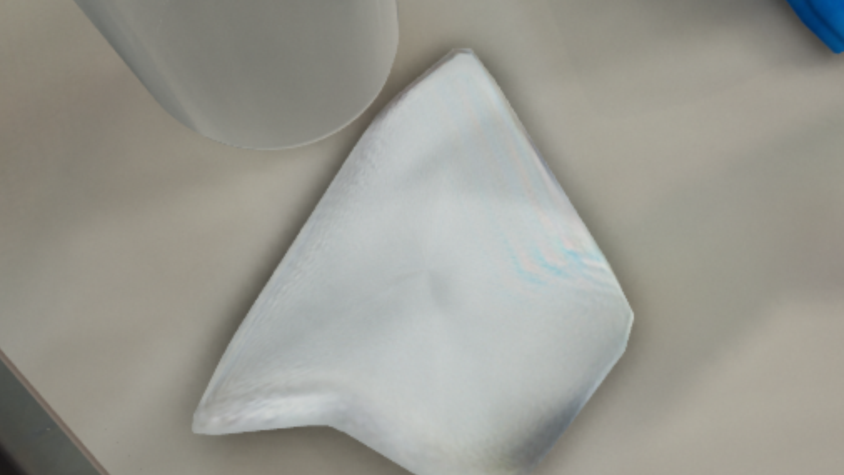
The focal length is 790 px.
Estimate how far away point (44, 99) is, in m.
0.255
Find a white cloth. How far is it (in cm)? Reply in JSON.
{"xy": [436, 339], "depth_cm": 22.0}
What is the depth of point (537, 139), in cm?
27.1
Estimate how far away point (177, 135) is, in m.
0.257
